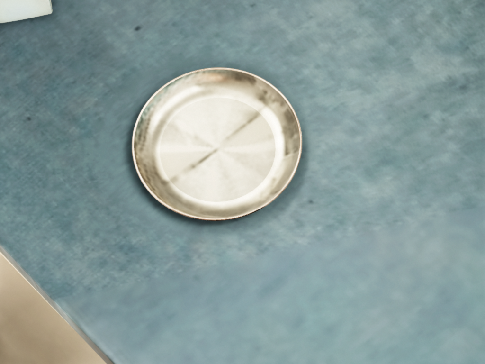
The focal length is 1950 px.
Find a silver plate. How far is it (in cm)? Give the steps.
Pixel: (187, 165)
Edge pixels: (131, 144), (302, 144)
Size in pixels = 302 - 131 = 171 px
Real size ≈ 13.8 cm
Distance from the camera = focal length × real size / size in pixels = 1950 × 13.8 / 171 = 157.4 cm
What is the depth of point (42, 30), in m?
1.638
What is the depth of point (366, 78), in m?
1.608
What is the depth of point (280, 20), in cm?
163.5
